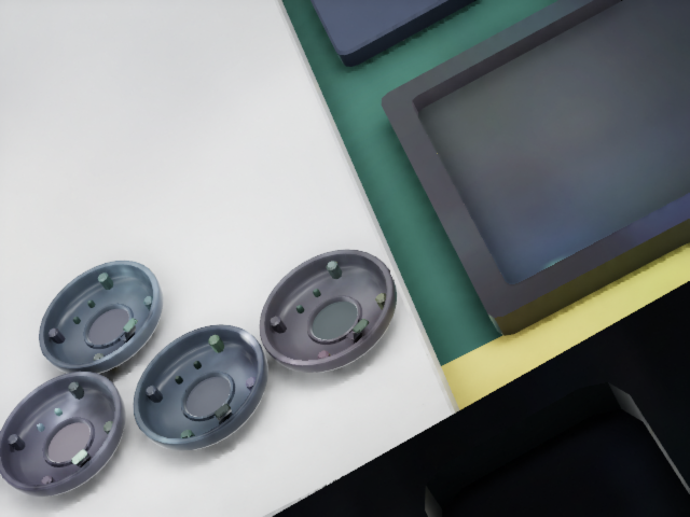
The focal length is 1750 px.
The depth of the spot at pixel (588, 139) is 55 cm.
The depth of the spot at pixel (223, 262) is 56 cm.
The depth of the spot at pixel (349, 169) is 57 cm.
The depth of the spot at pixel (454, 292) is 54 cm.
The depth of the spot at pixel (563, 214) is 53 cm.
The depth of the spot at pixel (417, 70) is 61 cm.
